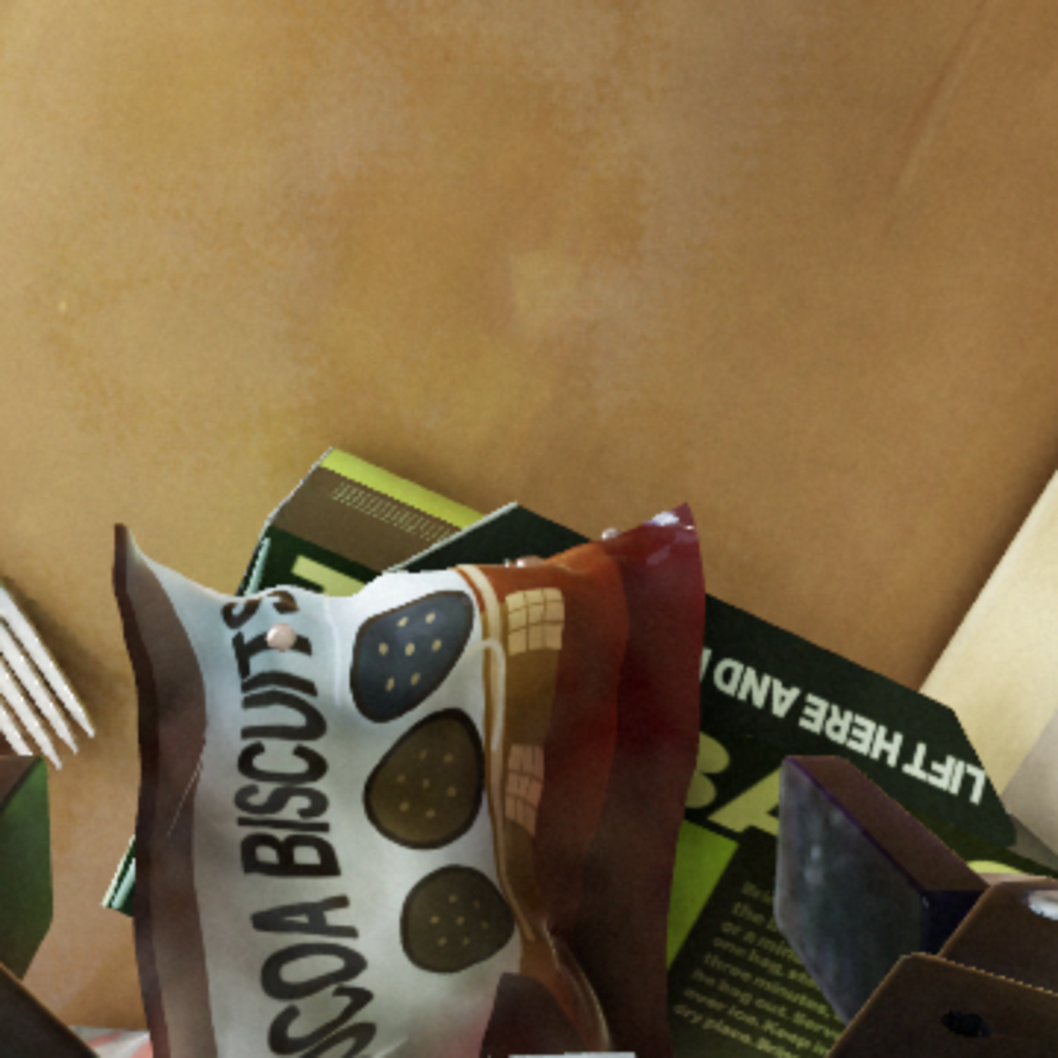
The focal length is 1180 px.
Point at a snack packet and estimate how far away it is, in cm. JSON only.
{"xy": [336, 909], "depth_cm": 14.3}
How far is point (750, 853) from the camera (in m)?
0.182
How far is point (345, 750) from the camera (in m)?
0.141
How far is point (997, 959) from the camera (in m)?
0.086
